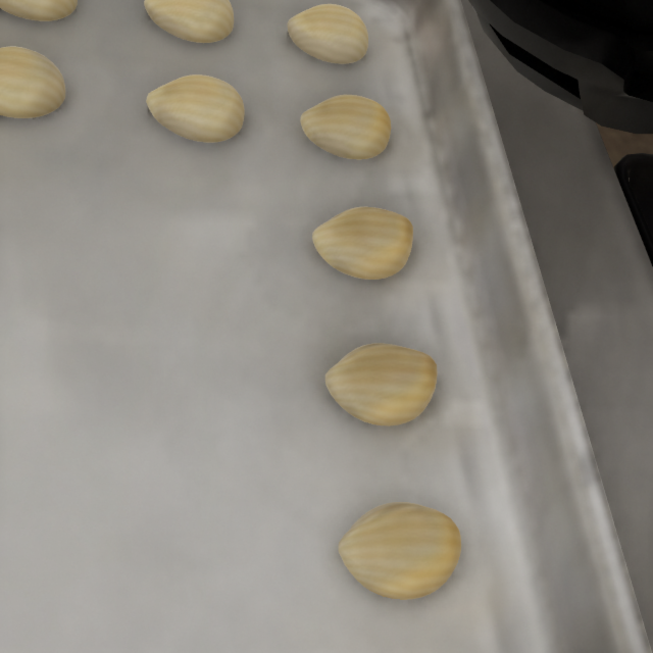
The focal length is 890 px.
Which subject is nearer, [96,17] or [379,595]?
[379,595]

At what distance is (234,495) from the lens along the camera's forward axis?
0.871ft

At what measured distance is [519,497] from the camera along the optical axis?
28.9 cm

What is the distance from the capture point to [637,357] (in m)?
0.343

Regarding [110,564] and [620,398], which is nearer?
[110,564]

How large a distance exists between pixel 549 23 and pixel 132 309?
208mm

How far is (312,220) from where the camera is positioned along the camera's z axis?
335 mm

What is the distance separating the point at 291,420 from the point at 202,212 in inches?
3.46

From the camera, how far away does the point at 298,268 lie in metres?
0.320

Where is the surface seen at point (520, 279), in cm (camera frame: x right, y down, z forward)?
(6.8, -1.7, 31.2)

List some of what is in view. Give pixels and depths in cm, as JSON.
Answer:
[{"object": "dough mound", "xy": [177, 106], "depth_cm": 33.4}]

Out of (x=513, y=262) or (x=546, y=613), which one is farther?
(x=513, y=262)

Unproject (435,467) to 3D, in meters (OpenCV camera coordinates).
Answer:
(0.035, 0.046, 0.289)

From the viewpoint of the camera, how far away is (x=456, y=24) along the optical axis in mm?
383

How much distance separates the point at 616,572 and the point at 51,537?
0.159m

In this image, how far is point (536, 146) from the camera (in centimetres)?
39.8

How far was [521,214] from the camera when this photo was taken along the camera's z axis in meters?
0.326

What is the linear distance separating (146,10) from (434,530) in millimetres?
250
